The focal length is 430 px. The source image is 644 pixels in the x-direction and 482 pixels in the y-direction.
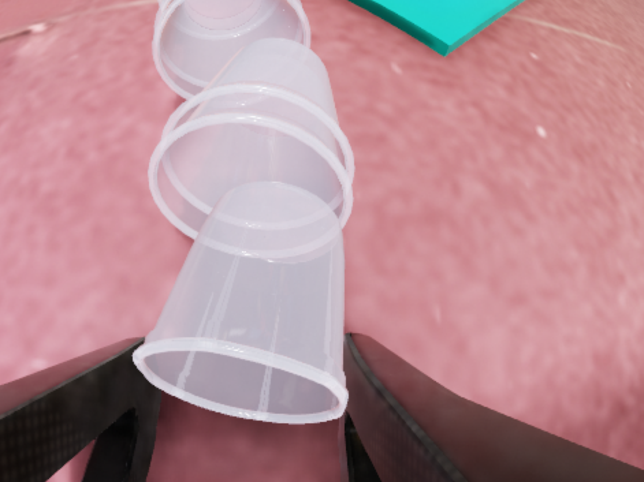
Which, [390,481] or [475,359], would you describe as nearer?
[390,481]

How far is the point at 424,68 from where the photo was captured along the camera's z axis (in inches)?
5.45

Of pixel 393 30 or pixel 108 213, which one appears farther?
pixel 393 30

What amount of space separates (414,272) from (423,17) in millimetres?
100

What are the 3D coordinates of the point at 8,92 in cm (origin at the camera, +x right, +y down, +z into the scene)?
(-10.8, -5.7, 11.7)

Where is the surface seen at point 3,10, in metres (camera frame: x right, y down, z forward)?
(-0.141, -0.113, 0.139)

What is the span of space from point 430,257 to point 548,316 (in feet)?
0.125

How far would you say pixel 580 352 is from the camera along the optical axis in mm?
102

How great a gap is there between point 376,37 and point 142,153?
0.297ft

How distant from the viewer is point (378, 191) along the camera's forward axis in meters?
0.114

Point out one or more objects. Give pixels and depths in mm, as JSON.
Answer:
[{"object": "clear cup", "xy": [272, 351], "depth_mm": 55}]

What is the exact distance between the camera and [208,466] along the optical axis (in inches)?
3.15

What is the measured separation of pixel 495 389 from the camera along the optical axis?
95 mm

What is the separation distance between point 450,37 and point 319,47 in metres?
0.048

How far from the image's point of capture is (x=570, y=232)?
11.8 centimetres

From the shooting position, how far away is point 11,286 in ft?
0.296

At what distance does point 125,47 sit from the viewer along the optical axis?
0.424 feet

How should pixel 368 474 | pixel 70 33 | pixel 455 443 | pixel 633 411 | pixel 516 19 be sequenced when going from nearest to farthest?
1. pixel 455 443
2. pixel 368 474
3. pixel 633 411
4. pixel 70 33
5. pixel 516 19
